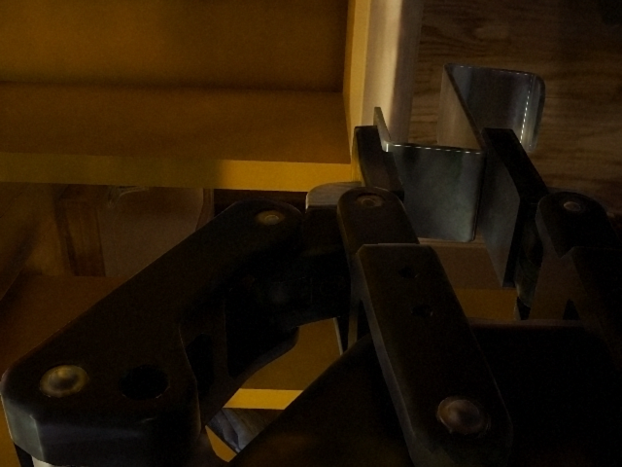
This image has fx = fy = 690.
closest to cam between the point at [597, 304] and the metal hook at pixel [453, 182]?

the point at [597, 304]

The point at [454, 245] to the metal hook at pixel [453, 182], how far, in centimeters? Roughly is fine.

approximately 91 centimeters

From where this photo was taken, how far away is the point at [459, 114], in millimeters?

approximately 179 millimeters

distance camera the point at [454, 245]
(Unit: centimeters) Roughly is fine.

approximately 105 centimeters

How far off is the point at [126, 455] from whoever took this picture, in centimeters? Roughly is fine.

approximately 8 centimeters

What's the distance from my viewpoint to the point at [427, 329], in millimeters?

approximately 85 millimeters

